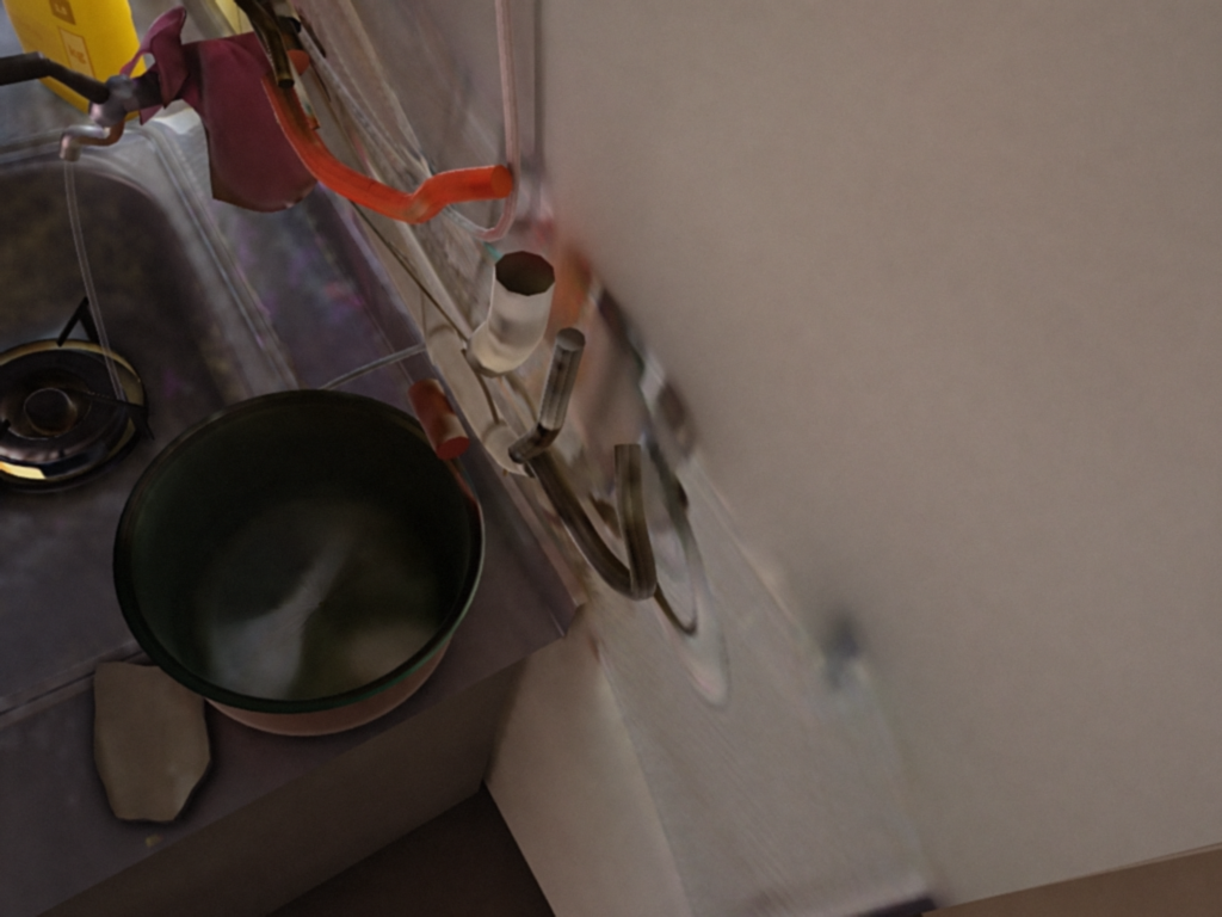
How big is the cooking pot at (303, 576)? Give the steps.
Real span ≈ 23.7 cm
Edge pixels: (156, 456), (446, 650)
Apparent span = √((446 − 156)² + (650 − 456)²) = 349 px
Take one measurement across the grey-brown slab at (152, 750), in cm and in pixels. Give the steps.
Real span ≈ 10.8 cm
Edge pixels: (151, 666), (154, 822)
Apparent span = √((154 − 151)² + (822 − 666)²) = 156 px
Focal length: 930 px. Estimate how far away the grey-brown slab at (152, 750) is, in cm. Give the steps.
Depth = focal length × real span ÷ apparent span = 930 × 10.8 ÷ 156 = 64.4 cm
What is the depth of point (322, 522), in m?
0.76
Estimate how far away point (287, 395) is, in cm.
66.6
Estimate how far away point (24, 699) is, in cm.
66.0
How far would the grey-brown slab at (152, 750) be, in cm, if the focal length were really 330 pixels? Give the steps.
Depth = focal length × real span ÷ apparent span = 330 × 10.8 ÷ 156 = 22.8 cm
